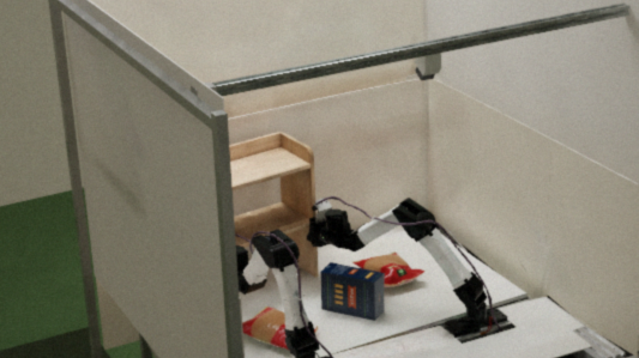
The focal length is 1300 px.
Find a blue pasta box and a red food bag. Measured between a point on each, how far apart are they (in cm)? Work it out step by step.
Blue pasta box: pixel (365, 298), depth ≈ 420.7 cm
Red food bag: pixel (393, 268), depth ≈ 439.6 cm
Gap across the image ≈ 14.4 cm
Depth gap = 439.6 - 420.7 = 18.9 cm
Total distance = √(gap across the image² + depth gap²) = √(14.4² + 18.9²) = 23.8 cm
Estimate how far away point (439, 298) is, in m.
4.341
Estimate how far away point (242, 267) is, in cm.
410.1
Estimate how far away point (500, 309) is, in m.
4.249
